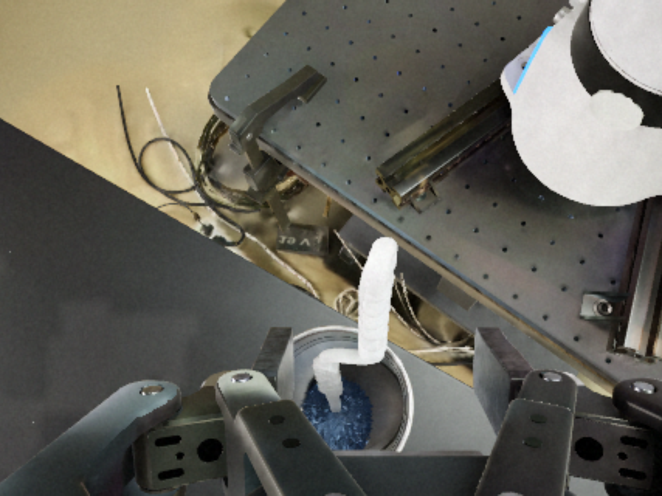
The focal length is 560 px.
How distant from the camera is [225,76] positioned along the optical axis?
0.571m

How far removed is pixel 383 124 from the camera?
0.543 m

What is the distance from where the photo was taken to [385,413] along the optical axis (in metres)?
0.504

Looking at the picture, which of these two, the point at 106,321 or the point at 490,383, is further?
the point at 106,321

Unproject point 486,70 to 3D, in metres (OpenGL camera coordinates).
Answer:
(0.154, 0.176, -0.551)

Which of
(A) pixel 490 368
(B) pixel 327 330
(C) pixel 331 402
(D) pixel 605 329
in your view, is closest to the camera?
(A) pixel 490 368

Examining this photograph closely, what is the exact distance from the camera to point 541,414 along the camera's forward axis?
10.3cm

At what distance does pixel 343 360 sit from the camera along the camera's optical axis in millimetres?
305

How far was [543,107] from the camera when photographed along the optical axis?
0.424 metres

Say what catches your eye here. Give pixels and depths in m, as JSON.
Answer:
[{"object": "bottle brush", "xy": [334, 413], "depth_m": 0.433}]

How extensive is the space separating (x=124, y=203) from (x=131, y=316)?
0.119m

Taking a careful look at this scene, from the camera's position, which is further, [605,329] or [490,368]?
[605,329]

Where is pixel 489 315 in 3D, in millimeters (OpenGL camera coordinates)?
(325, -139, -1143)

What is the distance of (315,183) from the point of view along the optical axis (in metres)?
0.561

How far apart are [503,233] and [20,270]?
474 millimetres

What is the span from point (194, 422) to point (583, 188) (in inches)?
15.70

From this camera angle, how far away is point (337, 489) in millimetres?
83

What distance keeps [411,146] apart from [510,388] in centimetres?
37.9
